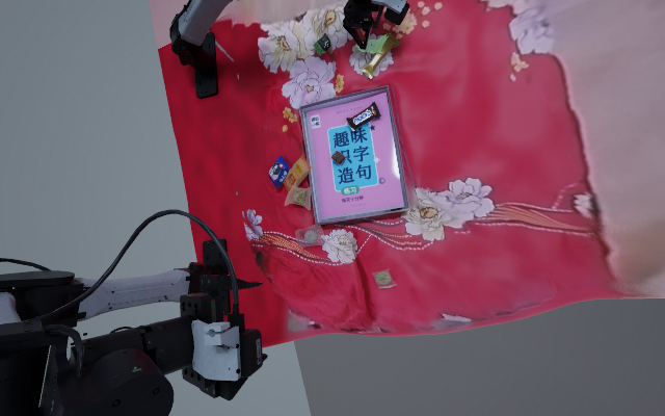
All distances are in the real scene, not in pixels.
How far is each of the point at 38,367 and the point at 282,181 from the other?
0.551m

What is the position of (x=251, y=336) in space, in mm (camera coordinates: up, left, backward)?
(-135, 85, -301)

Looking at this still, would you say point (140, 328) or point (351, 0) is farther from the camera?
point (351, 0)

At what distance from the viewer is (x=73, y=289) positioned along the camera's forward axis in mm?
436

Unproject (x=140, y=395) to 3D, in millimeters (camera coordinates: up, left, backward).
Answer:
(-146, 150, -224)

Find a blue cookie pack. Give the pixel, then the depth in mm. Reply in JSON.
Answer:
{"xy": [281, 166], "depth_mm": 728}

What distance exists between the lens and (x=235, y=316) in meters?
0.308

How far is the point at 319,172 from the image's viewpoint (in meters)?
0.744

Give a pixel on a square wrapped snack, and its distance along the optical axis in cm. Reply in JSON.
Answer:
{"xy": [297, 197], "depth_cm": 71.8}

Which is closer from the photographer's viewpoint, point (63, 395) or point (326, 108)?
point (63, 395)

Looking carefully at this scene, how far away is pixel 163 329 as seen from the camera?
313 millimetres

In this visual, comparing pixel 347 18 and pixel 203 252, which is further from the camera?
pixel 203 252

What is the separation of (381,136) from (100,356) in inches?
25.35

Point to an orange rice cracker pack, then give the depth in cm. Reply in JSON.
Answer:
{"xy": [301, 165], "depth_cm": 71.3}

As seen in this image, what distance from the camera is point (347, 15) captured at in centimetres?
63.4

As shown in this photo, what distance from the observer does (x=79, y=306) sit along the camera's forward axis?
0.447 metres

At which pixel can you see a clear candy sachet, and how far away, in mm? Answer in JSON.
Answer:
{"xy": [313, 237], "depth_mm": 707}

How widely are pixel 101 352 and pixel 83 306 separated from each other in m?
0.255

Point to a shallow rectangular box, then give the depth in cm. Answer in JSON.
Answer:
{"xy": [364, 95], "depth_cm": 72.8}

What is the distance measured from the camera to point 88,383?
0.736 ft

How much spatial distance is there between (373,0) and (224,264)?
715 millimetres

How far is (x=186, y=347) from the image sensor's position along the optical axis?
0.316 m
